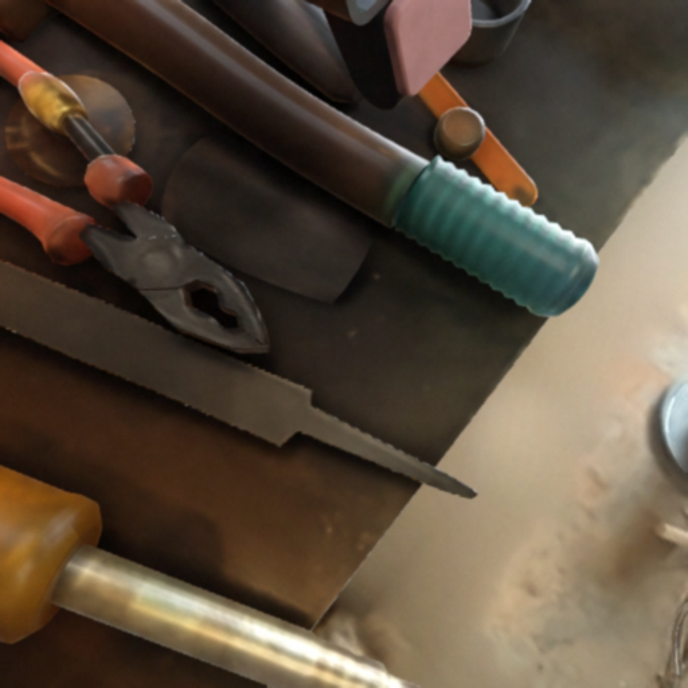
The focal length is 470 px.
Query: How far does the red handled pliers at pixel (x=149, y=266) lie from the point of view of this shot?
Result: Estimated at 18.1 cm.
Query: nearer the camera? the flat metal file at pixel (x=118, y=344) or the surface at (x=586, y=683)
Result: It's the flat metal file at pixel (x=118, y=344).
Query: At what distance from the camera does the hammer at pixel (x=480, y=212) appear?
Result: Close to 17.4 cm.
